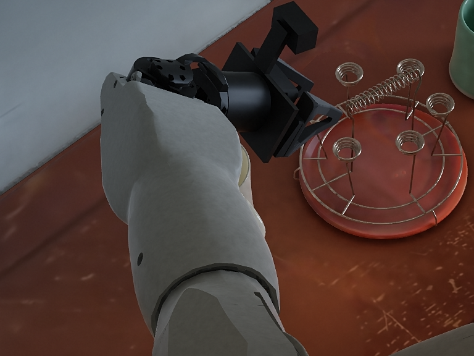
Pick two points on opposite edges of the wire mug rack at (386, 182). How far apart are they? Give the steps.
Physical span ≈ 17.8 cm
Edges: (300, 155), (460, 145)
Span in the image = √((460 - 300)² + (155 - 145)²) = 160 px
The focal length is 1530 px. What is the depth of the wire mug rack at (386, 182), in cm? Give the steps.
Distance from the camera = focal length × physical span / span in the image = 1530 × 17.8 / 160 = 170.2 cm
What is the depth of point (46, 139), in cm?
171.6
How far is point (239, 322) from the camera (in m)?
1.004
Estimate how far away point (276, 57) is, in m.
1.407
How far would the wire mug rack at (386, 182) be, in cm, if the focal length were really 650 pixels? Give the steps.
Distance from the camera = focal length × physical span / span in the image = 650 × 17.8 / 160 = 72.3 cm
